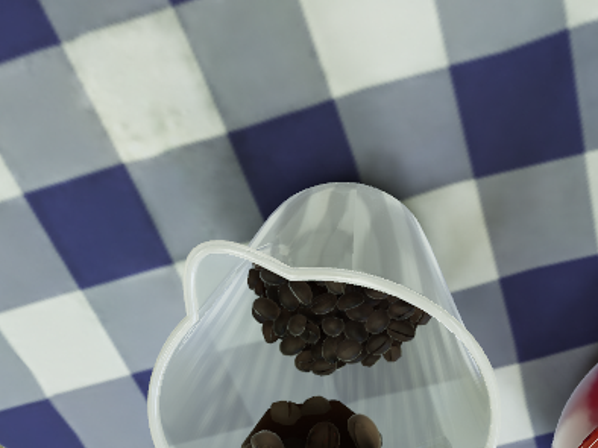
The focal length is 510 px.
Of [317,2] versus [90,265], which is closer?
[317,2]

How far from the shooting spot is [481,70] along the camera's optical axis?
16.4 centimetres

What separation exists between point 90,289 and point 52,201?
3.9 centimetres

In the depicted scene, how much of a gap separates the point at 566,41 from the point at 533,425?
0.551 ft

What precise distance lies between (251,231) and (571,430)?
139mm

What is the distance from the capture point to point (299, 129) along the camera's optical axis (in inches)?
7.11

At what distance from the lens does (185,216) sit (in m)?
0.20

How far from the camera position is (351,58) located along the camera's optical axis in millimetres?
168

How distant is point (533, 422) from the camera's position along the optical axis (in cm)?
22.2

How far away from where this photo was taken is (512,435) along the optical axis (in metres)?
0.23

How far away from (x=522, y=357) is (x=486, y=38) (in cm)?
13.3

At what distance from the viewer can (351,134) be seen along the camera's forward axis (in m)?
0.18

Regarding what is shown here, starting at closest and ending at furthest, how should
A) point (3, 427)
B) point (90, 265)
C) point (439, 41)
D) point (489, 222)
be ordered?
1. point (439, 41)
2. point (489, 222)
3. point (90, 265)
4. point (3, 427)

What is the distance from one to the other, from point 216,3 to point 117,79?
4.4 cm

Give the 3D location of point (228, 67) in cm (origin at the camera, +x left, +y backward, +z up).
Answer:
(2.3, -17.5, 5.3)

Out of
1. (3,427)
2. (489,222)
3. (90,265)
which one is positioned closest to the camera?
(489,222)

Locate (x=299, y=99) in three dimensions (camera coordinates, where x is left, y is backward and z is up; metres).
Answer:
(-0.001, -0.176, 0.043)

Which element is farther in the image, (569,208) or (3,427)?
(3,427)

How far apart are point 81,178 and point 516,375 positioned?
19.3 centimetres

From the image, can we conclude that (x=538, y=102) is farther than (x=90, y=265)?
No

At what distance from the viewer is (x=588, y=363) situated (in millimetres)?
206

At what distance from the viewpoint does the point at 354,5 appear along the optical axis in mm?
161

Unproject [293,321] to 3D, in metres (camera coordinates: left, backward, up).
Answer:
(0.001, -0.176, -0.033)
